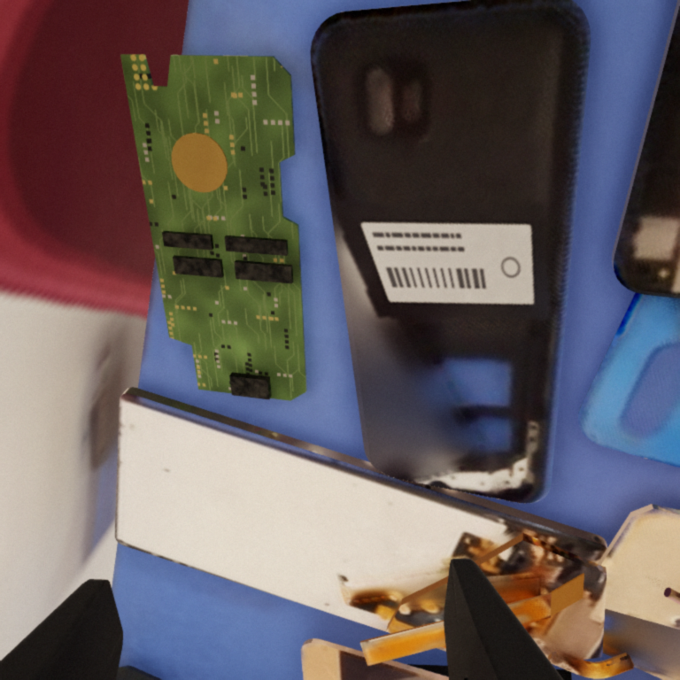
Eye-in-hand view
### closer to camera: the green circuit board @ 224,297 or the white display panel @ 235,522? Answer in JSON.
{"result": "green circuit board"}

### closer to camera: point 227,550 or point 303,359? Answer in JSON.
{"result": "point 303,359"}

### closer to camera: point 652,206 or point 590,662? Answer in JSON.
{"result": "point 652,206"}

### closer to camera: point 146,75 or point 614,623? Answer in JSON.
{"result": "point 146,75"}

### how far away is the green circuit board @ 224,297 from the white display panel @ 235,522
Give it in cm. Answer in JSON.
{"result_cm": 8.7}

